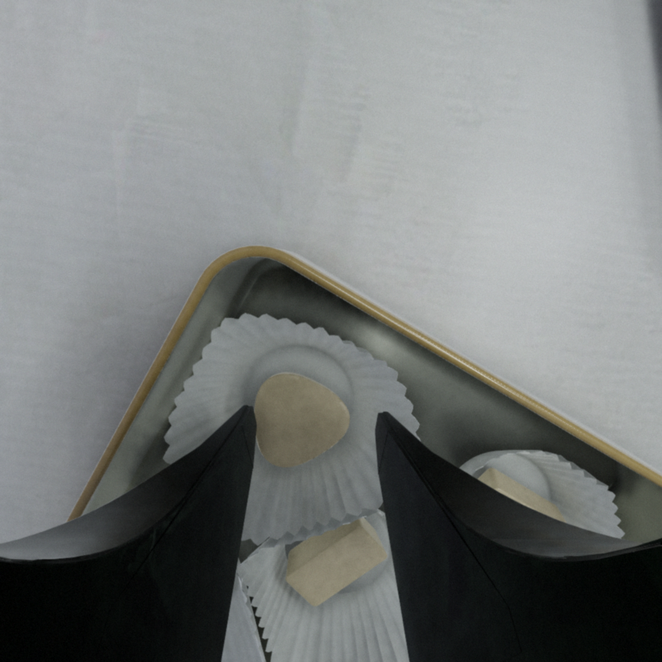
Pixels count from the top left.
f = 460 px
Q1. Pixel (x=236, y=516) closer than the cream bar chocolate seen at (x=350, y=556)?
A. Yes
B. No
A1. A. Yes

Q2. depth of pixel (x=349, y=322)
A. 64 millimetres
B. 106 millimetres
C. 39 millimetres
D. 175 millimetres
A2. D. 175 millimetres

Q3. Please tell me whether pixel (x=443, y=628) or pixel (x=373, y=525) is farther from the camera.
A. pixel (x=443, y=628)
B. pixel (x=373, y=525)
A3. B. pixel (x=373, y=525)

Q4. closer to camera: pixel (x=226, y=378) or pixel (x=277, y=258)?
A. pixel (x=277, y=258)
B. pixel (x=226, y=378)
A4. A. pixel (x=277, y=258)

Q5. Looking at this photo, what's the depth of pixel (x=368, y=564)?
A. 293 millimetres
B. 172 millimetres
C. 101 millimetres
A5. B. 172 millimetres

